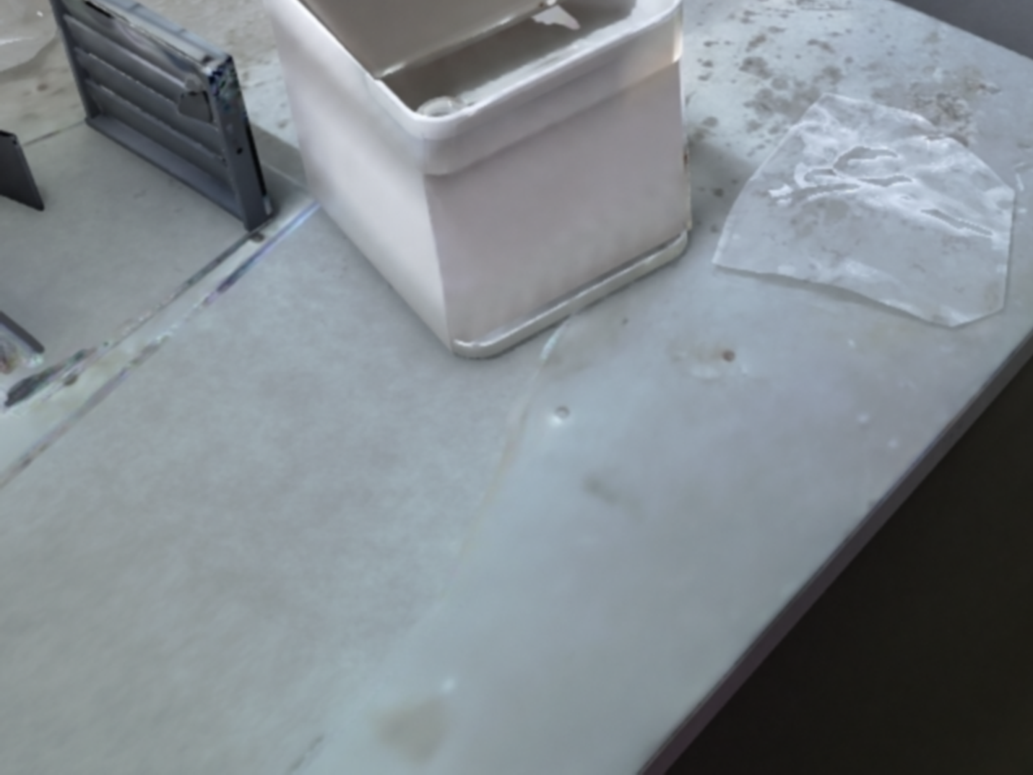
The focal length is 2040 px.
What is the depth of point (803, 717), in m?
1.06
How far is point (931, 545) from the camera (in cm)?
110.2
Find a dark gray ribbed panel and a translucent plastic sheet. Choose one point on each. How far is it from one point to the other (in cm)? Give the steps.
Dark gray ribbed panel: at (242, 177), depth: about 108.4 cm
Translucent plastic sheet: at (843, 177), depth: about 109.5 cm
Gap across the image: about 32.0 cm
Depth gap = 109.5 - 108.4 = 1.1 cm
Total distance = sqrt(gap across the image^2 + depth gap^2) = sqrt(32.0^2 + 1.1^2) = 32.0 cm
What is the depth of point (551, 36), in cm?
100.3
